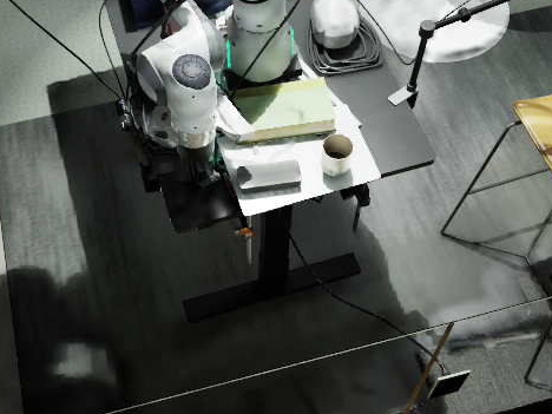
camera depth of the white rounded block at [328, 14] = 1.81 m.
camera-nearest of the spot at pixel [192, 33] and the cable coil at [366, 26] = The spot at pixel [192, 33].
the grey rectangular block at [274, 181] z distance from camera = 1.58 m.
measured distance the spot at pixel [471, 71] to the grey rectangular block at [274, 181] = 1.74 m.
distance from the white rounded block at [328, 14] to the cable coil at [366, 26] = 0.14 m.
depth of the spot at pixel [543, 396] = 2.40 m.
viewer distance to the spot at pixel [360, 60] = 1.84 m.
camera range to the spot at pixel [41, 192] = 2.76 m.
